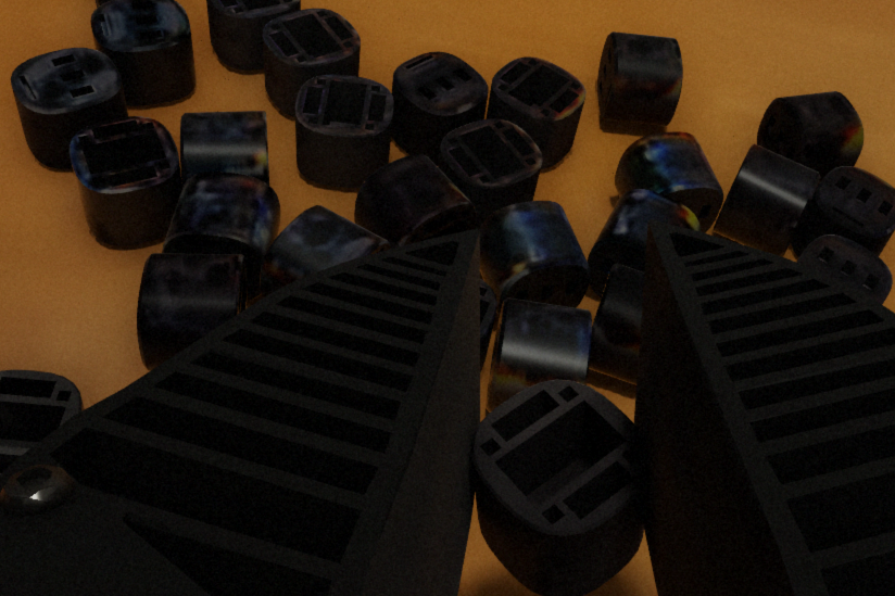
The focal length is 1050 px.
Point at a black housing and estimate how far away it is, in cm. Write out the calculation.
Location: (552, 451)
Edges: (475, 499), (649, 479)
Size in the image = sqrt((649 - 475)^2 + (499 - 479)^2) = 175 px
Actual size: about 1.7 cm
Distance from the camera = focal length * actual size / size in the image = 1050 * 1.7 / 175 = 10.2 cm
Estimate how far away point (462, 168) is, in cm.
16.7
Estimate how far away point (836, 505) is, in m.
0.060
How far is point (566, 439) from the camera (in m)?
0.102
